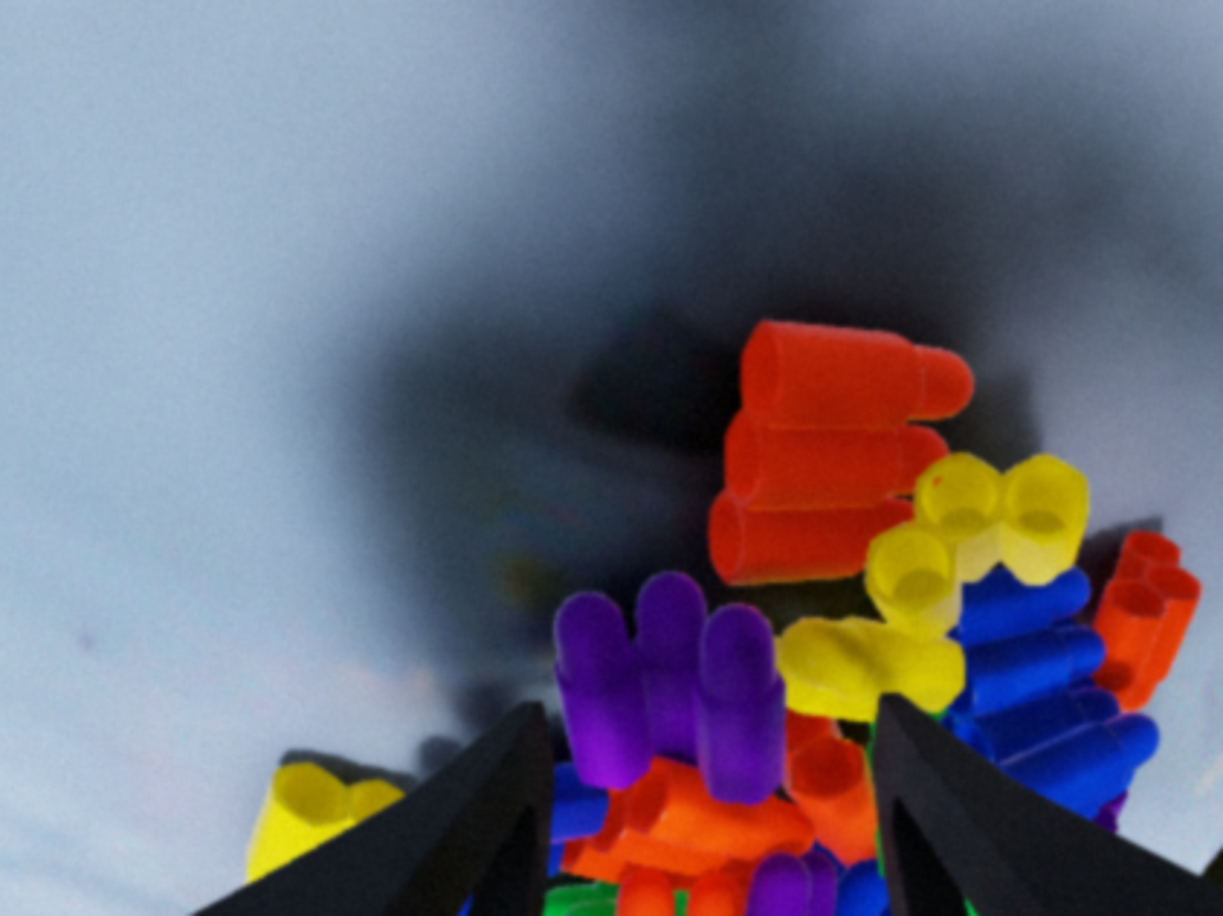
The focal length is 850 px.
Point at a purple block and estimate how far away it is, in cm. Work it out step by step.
Position in the image: (633, 700)
Edges: (556, 688), (785, 688)
Apparent size = 785 - 556 = 229 px
Real size: about 3.7 cm
Depth = focal length * real size / apparent size = 850 * 3.7 / 229 = 13.7 cm
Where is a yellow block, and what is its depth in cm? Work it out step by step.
Position in the image: (969, 543)
Edges: (866, 584), (1084, 475)
Apparent size = sqrt((1084 - 866)^2 + (584 - 475)^2) = 244 px
Real size: about 4.0 cm
Depth = focal length * real size / apparent size = 850 * 4.0 / 244 = 13.9 cm
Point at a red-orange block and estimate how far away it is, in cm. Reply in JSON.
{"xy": [801, 389], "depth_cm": 11.8}
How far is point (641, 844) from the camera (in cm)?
14.7
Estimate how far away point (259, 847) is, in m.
0.13
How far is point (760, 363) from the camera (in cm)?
13.0
